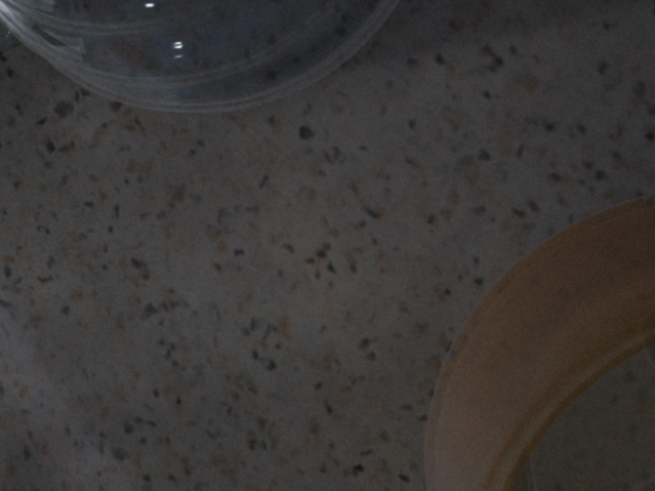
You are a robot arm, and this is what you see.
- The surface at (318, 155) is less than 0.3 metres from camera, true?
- Yes
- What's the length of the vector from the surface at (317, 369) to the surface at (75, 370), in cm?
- 6.3 centimetres
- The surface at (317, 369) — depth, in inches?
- 7.1 inches
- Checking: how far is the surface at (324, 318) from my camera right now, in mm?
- 179 millimetres
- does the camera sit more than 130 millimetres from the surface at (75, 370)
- Yes
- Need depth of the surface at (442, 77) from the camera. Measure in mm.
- 173 millimetres
